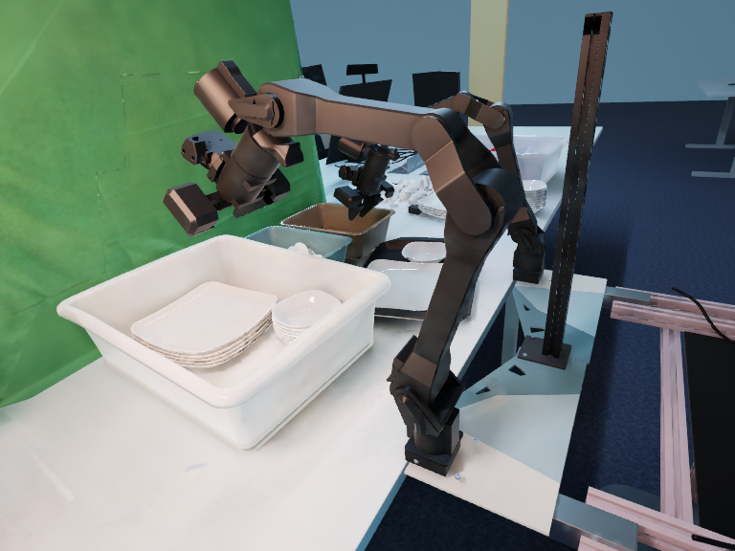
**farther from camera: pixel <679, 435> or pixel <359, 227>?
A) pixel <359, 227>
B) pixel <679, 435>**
A

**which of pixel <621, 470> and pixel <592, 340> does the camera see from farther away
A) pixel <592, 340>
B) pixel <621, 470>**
B

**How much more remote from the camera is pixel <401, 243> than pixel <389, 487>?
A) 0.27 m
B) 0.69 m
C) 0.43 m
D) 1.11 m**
B

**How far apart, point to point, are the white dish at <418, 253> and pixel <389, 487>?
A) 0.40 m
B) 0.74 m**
B

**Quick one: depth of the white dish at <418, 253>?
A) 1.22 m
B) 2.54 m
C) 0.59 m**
A

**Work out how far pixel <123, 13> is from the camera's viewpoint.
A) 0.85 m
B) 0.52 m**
A

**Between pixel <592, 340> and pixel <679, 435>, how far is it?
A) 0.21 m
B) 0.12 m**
A

